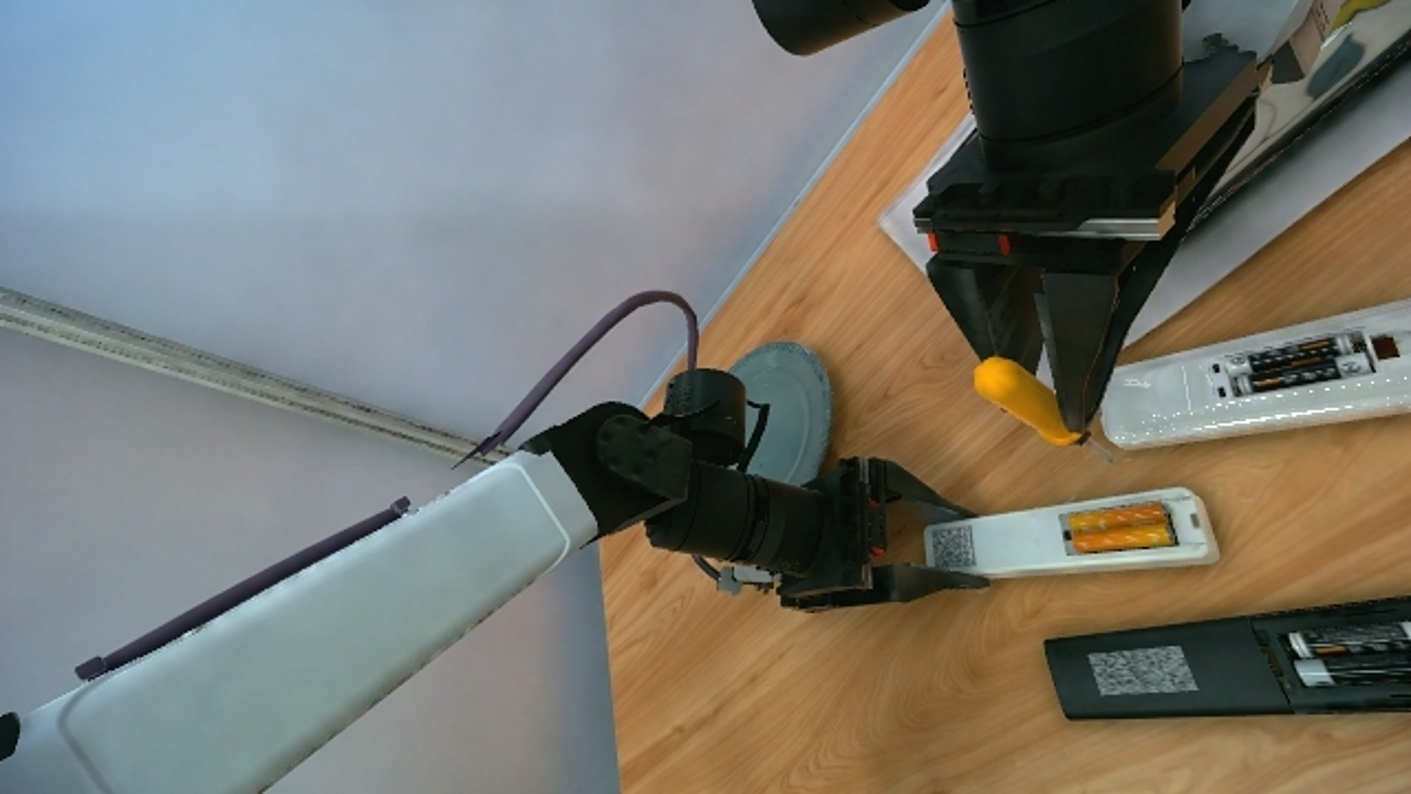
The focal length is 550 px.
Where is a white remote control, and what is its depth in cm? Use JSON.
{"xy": [975, 539], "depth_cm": 35.4}
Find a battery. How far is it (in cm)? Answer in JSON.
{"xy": [1248, 365], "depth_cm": 27.3}
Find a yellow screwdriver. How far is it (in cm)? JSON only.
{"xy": [1013, 395], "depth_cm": 20.6}
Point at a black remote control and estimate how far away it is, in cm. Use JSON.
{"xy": [1143, 658], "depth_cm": 27.3}
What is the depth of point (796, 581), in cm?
36.7
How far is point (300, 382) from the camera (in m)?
0.748
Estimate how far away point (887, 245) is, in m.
0.550
